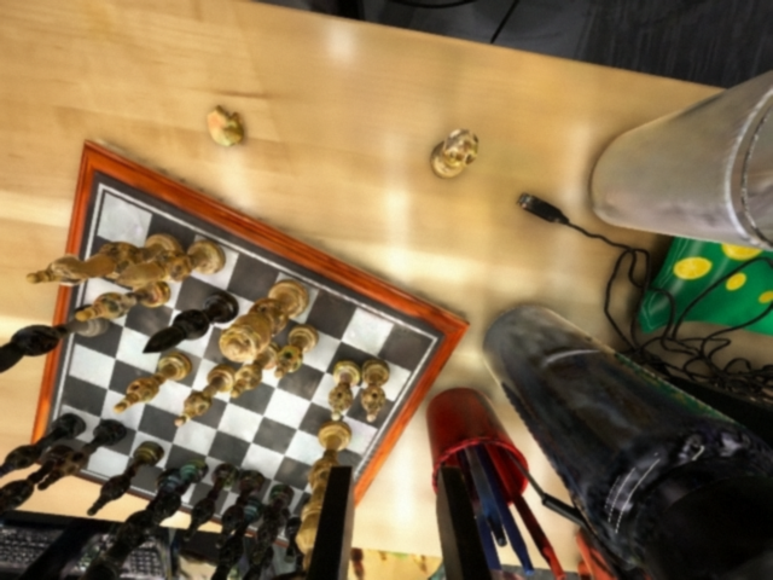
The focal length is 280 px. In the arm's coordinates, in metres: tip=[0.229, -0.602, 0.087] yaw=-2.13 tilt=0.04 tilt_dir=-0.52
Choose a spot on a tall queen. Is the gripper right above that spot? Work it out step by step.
Tall queen: pixel (269, 319)
Going straight down, the gripper lands at: (390, 308)
Error right in the picture: about -0.087 m
Error up in the picture: about 0.015 m, after correcting for the viewing angle (in raw pixels, the point is below the landing spot)
Picture right, in the arm's axes = (cos(yaw), sin(yaw)) = (cos(-2.13), sin(-2.13)) = (-0.531, -0.848)
Picture up, in the arm's axes = (-sin(yaw), cos(yaw)) = (0.848, -0.531)
Move = error right * picture right + error up * picture up = -0.087 * (-0.531, -0.848) + 0.015 * (0.848, -0.531) = (0.059, 0.066) m
New position = tip + move = (0.229, -0.602) + (0.059, 0.066) = (0.288, -0.536) m
Length of the move = sqrt(0.059^2 + 0.066^2) = 0.089 m
Lined up (within 0.02 m)? 0.089 >= 0.02, so no
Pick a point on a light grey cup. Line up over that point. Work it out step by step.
Light grey cup: pixel (641, 163)
Going straight down, the gripper lands at: (390, 308)
Error right in the picture: about 0.174 m
Error up in the picture: about 0.121 m
Picture right, in the arm's axes = (cos(yaw), sin(yaw)) = (cos(-2.13), sin(-2.13)) = (-0.531, -0.848)
Picture up, in the arm's axes = (-sin(yaw), cos(yaw)) = (0.848, -0.531)
Move = error right * picture right + error up * picture up = 0.174 * (-0.531, -0.848) + 0.121 * (0.848, -0.531) = (0.010, -0.212) m
New position = tip + move = (0.229, -0.602) + (0.010, -0.212) = (0.239, -0.814) m
Length of the move = sqrt(0.010^2 + (-0.212)^2) = 0.212 m
Lined up before moving (within 0.02 m)? 0.212 >= 0.02, so no
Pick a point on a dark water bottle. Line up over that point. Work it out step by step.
Dark water bottle: pixel (629, 438)
Going straight down, the gripper lands at: (390, 308)
Error right in the picture: about 0.111 m
Error up in the picture: about -0.013 m
Picture right, in the arm's axes = (cos(yaw), sin(yaw)) = (cos(-2.13), sin(-2.13)) = (-0.531, -0.848)
Picture up, in the arm's axes = (-sin(yaw), cos(yaw)) = (0.848, -0.531)
Move = error right * picture right + error up * picture up = 0.111 * (-0.531, -0.848) + (-0.013) * (0.848, -0.531) = (-0.070, -0.087) m
New position = tip + move = (0.229, -0.602) + (-0.070, -0.087) = (0.159, -0.689) m
Length of the move = sqrt((-0.070)^2 + (-0.087)^2) = 0.112 m
Lined up before moving (within 0.02 m)? 0.112 >= 0.02, so no
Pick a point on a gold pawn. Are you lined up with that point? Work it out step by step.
Gold pawn: pixel (146, 387)
Going straight down, the gripper lands at: (390, 308)
Error right in the picture: about -0.209 m
Error up in the picture: about -0.054 m
Picture right, in the arm's axes = (cos(yaw), sin(yaw)) = (cos(-2.13), sin(-2.13)) = (-0.531, -0.848)
Picture up, in the arm's axes = (-sin(yaw), cos(yaw)) = (0.848, -0.531)
Move = error right * picture right + error up * picture up = -0.209 * (-0.531, -0.848) + (-0.054) * (0.848, -0.531) = (0.065, 0.206) m
New position = tip + move = (0.229, -0.602) + (0.065, 0.206) = (0.294, -0.396) m
Length of the move = sqrt(0.065^2 + 0.206^2) = 0.216 m
Lined up (within 0.02 m)? 0.216 >= 0.02, so no
